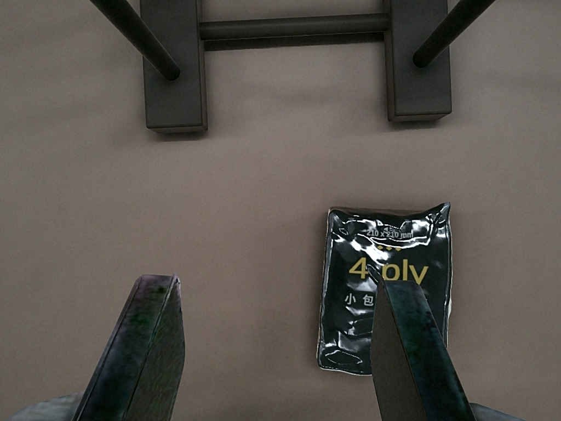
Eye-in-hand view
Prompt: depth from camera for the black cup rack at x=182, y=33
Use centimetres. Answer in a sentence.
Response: The black cup rack at x=182, y=33 sits about 20.8 cm away.

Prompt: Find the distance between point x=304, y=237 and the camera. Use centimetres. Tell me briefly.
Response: Roughly 22.6 cm.

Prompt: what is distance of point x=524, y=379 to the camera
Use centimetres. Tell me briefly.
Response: 22.6 cm, roughly.

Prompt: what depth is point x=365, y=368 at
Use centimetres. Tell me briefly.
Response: About 20.3 cm.

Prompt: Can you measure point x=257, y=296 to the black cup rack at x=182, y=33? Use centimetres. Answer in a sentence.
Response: I get 12.3 cm.

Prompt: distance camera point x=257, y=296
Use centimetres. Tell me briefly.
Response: About 22.7 cm.

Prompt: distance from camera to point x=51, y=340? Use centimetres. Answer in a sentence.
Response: The depth is 22.9 cm.

